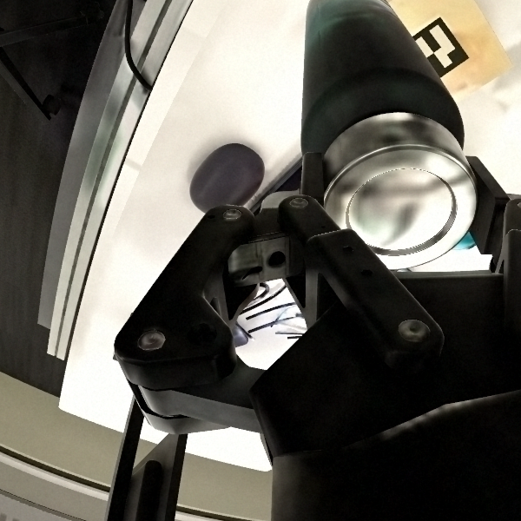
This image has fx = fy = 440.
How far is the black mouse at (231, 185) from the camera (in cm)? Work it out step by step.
Physical size: about 7.7 cm
Opposite edges: (205, 158), (247, 201)
Size in the image = sqrt((247 - 205)^2 + (201 - 158)^2) = 60 px
Distance from the camera = focal length * physical size / size in the image = 440 * 7.7 / 60 = 56.5 cm
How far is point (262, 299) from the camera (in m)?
0.739
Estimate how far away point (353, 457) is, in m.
0.047
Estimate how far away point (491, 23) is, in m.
0.429
